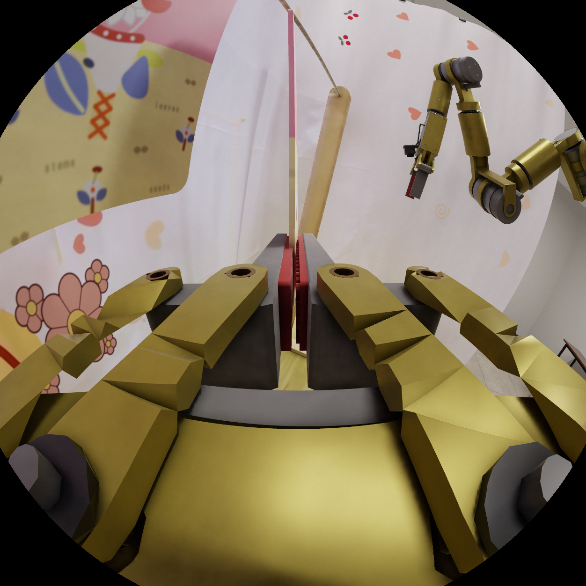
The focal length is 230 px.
<question>How far is the wooden drying rack located at [334, 109] from where the picture was taken?</question>
<answer>roughly 222 millimetres</answer>
<question>Which is the more faraway one, the surface at [124, 179] or the surface at [429, 399]?</question>
<answer>the surface at [124, 179]</answer>
<question>Depth reading at the surface at [423, 435]?</question>
<answer>roughly 13 millimetres</answer>
